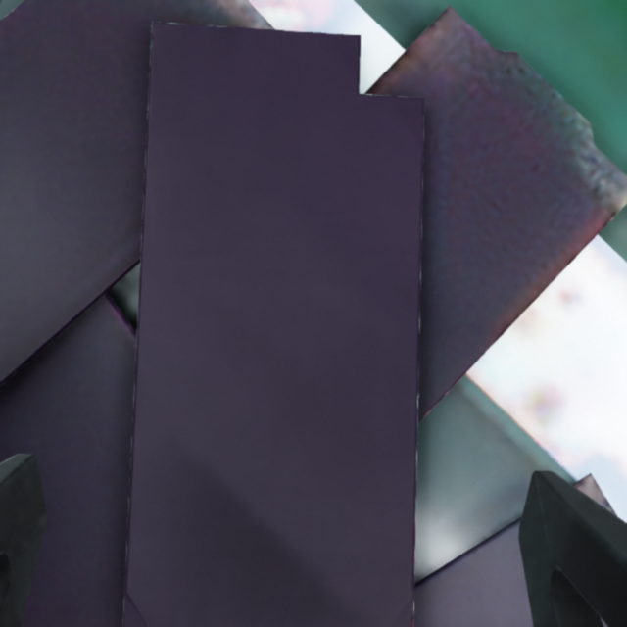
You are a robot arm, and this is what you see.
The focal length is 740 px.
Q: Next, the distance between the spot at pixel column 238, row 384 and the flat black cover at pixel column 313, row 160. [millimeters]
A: Around 54 millimeters.
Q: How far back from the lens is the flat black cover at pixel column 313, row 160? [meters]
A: Around 0.17 meters.
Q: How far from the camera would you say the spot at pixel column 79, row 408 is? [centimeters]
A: Around 17 centimeters.
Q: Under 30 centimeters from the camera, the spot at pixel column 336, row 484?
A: Yes.
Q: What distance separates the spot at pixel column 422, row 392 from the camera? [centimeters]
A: Around 18 centimeters.
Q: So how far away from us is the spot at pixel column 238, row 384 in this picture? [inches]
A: Around 6 inches.
